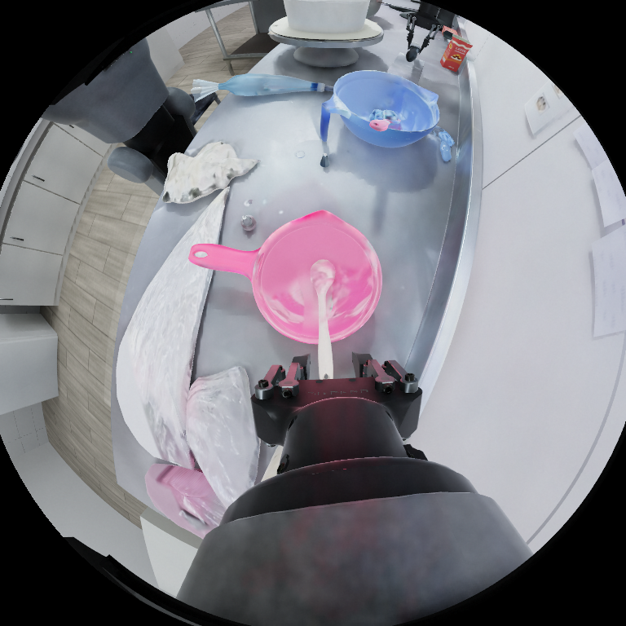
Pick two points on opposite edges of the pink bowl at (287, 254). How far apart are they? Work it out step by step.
Physical span ≈ 16.3 cm
Opposite edges: (259, 309), (334, 214)
Span in pixels = √((334 - 259)² + (309 - 214)²) = 121 px
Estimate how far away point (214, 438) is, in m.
0.314
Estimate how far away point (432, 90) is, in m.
0.355
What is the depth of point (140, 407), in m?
0.357
